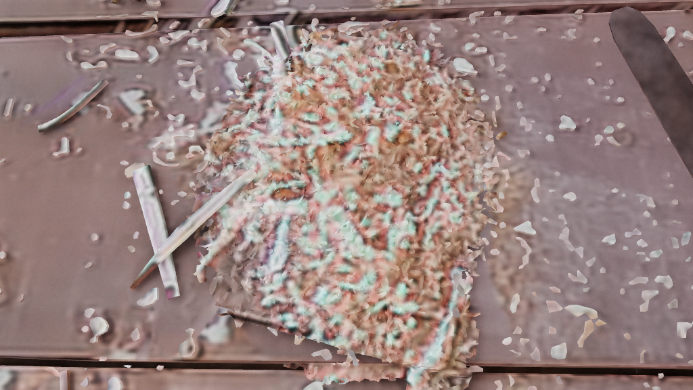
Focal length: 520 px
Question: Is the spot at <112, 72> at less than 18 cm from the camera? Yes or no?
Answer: no

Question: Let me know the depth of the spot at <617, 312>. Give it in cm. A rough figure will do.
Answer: about 24 cm

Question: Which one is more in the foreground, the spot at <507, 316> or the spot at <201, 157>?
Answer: the spot at <507, 316>

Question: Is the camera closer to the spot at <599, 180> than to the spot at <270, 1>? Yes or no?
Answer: yes

